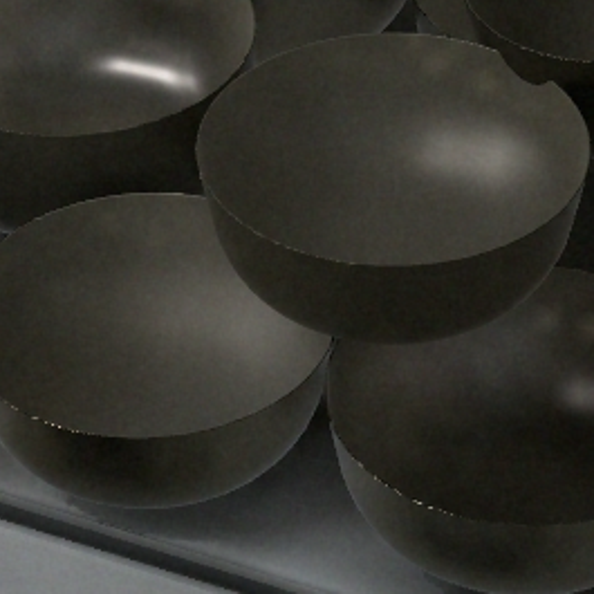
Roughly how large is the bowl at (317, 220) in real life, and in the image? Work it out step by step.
Physical size ≈ 12.1 cm
Edges: (203, 189), (582, 189)
Size in pixels = 582 - 203 = 379 px
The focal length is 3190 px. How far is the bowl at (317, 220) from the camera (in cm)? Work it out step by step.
Distance = focal length × physical size / size in pixels = 3190 × 12.1 / 379 = 101.8 cm
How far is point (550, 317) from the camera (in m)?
1.046
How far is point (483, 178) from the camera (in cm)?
105.5
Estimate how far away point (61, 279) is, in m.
1.086
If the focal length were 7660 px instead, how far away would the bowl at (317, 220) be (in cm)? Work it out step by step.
Distance = focal length × physical size / size in pixels = 7660 × 12.1 / 379 = 244.6 cm
